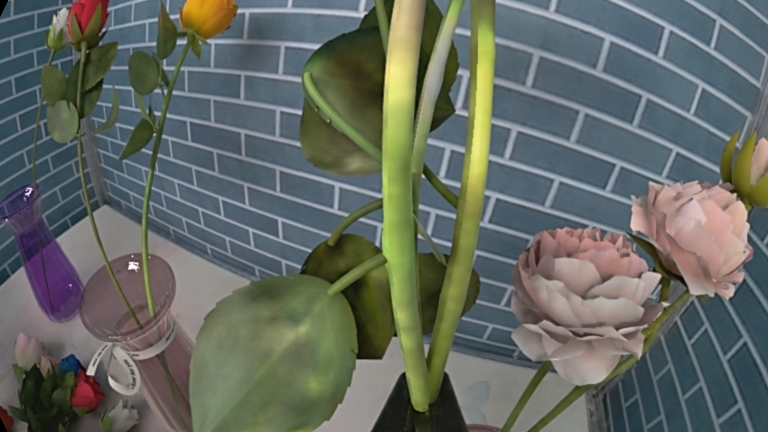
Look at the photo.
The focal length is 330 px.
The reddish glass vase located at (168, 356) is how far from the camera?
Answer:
The reddish glass vase located at (168, 356) is at a depth of 7.9 inches.
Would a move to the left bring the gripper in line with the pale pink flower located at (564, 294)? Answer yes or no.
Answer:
no
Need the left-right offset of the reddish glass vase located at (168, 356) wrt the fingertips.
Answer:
The horizontal offset in the image from the tool tip to the reddish glass vase located at (168, 356) is 8.9 inches to the left.
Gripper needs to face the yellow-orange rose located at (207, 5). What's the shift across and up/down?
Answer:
In the plane at right angles to the fingers, the tool must move to align with the yellow-orange rose located at (207, 5) by 8.2 inches to the left and 7.2 inches up.
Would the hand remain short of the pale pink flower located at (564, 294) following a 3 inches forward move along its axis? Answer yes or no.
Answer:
no
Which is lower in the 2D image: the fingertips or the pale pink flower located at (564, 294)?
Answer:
The fingertips are lower in the 2D image.
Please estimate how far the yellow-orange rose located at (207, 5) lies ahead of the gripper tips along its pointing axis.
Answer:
For the fingertips to be even with the yellow-orange rose located at (207, 5), the arm must advance 7.9 inches.
